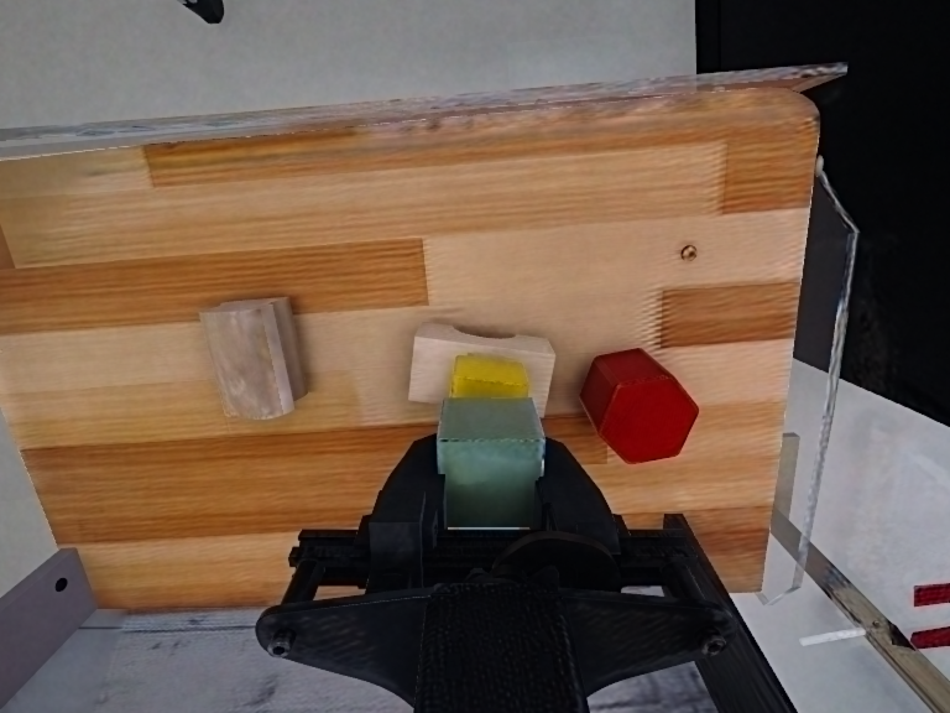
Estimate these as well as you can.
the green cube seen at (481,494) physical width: 3 cm.
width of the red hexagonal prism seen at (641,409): 5 cm.
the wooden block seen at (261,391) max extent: 5 cm.
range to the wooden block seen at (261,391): 21 cm.
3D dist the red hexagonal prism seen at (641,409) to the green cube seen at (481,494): 9 cm.
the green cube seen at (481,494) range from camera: 14 cm.
